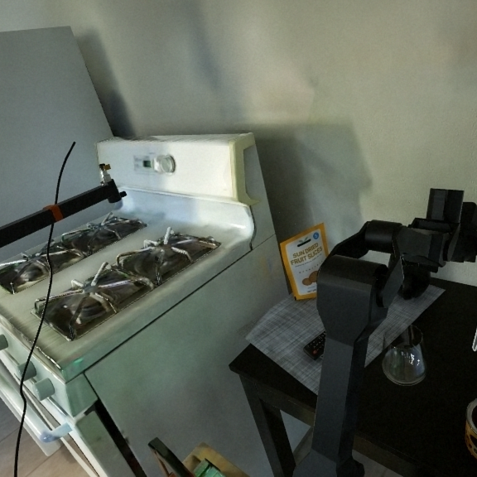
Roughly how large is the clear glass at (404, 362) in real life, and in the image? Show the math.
True size ≈ 11.6 cm
Opposite edges: (404, 322), (404, 385)
Size in the image = 385 - 322 = 63 px
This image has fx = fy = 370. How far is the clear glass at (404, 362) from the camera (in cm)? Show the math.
Depth = focal length × true size / size in the image = 370 × 11.6 / 63 = 68.1 cm
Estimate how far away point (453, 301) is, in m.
0.916
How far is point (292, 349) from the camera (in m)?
0.864
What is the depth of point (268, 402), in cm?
85.5
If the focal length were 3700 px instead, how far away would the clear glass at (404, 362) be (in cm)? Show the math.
Depth = focal length × true size / size in the image = 3700 × 11.6 / 63 = 681.3 cm
